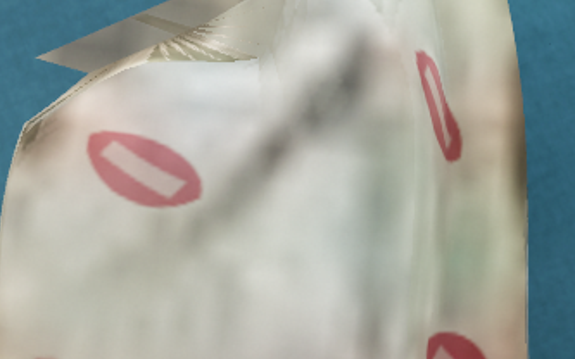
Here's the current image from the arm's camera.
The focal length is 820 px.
At what distance from the camera does the spot at (228,104) appear? A rough figure will do.
Answer:
The range from the camera to the spot at (228,104) is 12 cm.
Say the depth of the spot at (556,78). A rough figure will do.
Answer:
Along the camera's viewing axis, the spot at (556,78) is 26 cm out.
How long would a straight line from the spot at (505,340) to the spot at (244,261) be? A rough figure will do.
Answer:
Taking depth into account, the spot at (505,340) and the spot at (244,261) are 4 cm apart.
Distance of the spot at (244,261) from the lens? A rough figure will do.
Answer:
From the lens, the spot at (244,261) is about 12 cm away.
the depth at the spot at (106,206)? A rough figure will do.
Answer:
As far as I can tell, the spot at (106,206) is 12 cm from the camera.
Camera-to-spot at (30,156) range? A rough figure will do.
Answer:
The camera depth at the spot at (30,156) is 12 cm.
Could you estimate how far the spot at (505,340) is from the camera? A rough figure will do.
Answer:
The spot at (505,340) is at a depth of 13 cm.
What's the distance from my viewpoint to the spot at (247,197)? A rough figure will do.
Answer:
Looking through the camera, the spot at (247,197) is about 12 cm away.
